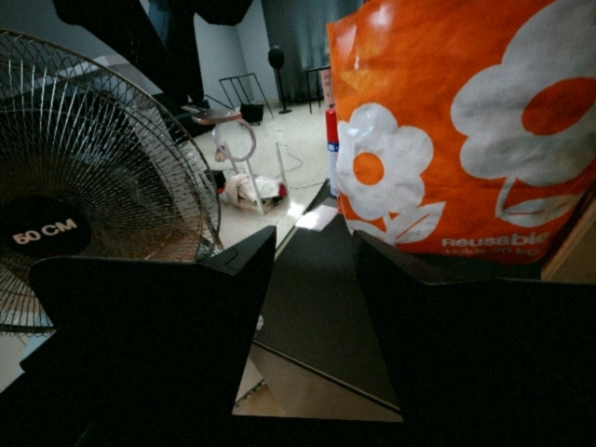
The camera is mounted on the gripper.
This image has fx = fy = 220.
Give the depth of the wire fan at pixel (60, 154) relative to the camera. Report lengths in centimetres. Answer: 34.0 cm
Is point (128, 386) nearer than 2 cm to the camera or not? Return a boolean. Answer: False
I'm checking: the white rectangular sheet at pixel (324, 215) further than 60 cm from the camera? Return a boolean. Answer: False
